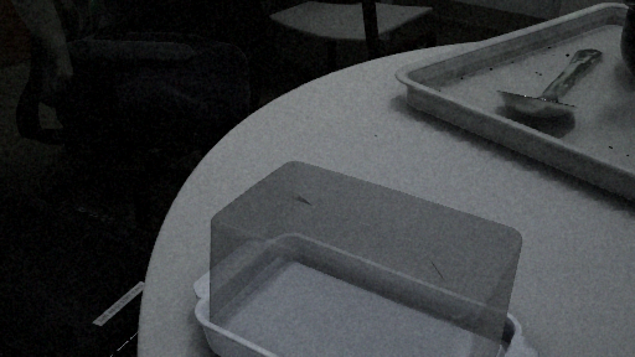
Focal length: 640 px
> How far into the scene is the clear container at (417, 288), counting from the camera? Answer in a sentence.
In this image, the depth of the clear container at (417, 288) is roughly 0.27 m.
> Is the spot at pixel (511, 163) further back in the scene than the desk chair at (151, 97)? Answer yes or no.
No
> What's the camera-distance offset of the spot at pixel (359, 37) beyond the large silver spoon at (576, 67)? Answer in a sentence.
The offset in depth of the spot at pixel (359, 37) relative to the large silver spoon at (576, 67) is 1.13 m.
